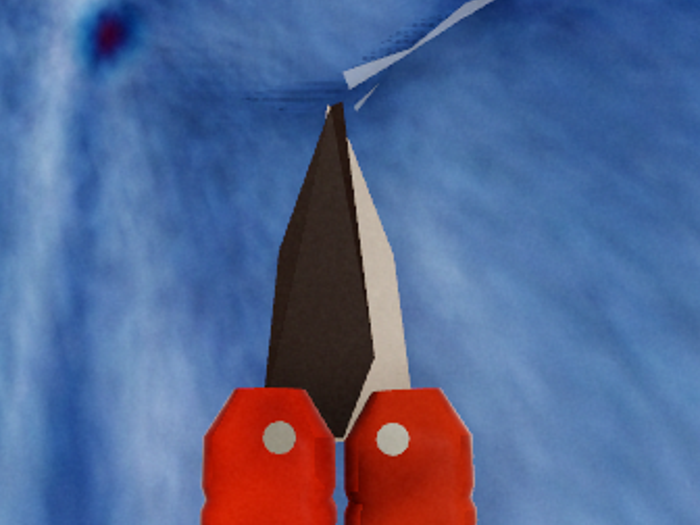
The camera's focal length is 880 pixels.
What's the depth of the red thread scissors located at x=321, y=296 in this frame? 7.6 cm
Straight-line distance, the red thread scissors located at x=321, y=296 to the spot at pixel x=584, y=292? 2.4 cm
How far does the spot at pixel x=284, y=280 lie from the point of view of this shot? 7.6 cm
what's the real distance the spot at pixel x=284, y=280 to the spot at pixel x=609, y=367 2.9 cm
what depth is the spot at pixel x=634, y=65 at 7.8 cm
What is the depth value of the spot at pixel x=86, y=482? 8.7 cm
